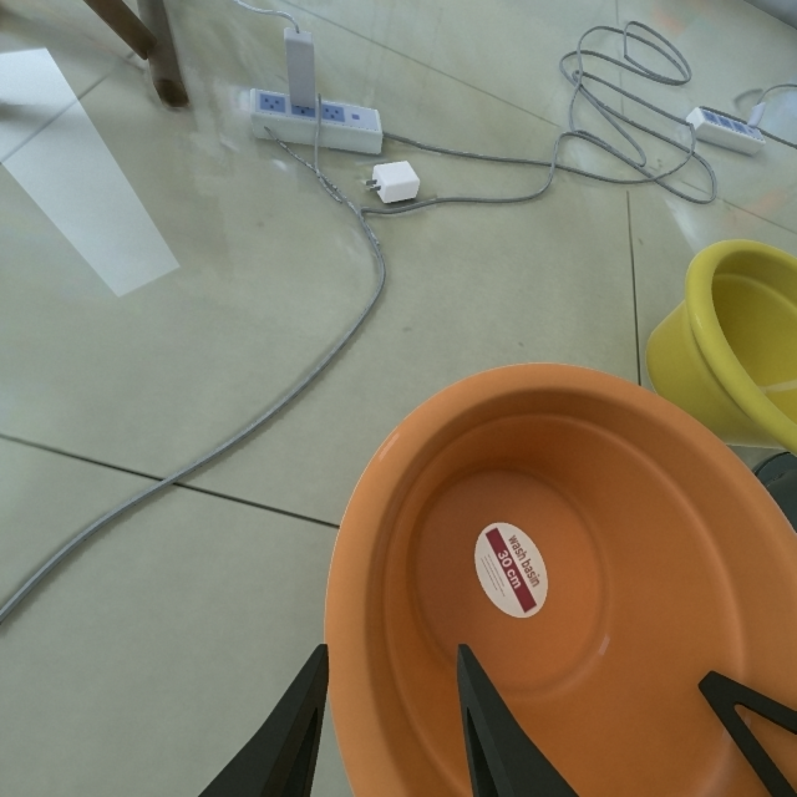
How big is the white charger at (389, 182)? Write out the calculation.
Actual size ≈ 7.0 cm
Edges: (369, 185), (418, 178)
Size in the image = √((418 - 369)² + (185 - 178)²) = 49 px
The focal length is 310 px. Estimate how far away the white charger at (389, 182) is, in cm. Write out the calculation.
Depth = focal length · actual size / size in the image = 310 · 7.0 / 49 = 44.3 cm
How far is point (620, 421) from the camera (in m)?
0.228
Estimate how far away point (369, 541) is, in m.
0.168
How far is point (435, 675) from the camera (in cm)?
22.3
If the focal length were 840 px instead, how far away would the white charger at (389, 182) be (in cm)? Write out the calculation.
Depth = focal length · actual size / size in the image = 840 · 7.0 / 49 = 120.0 cm
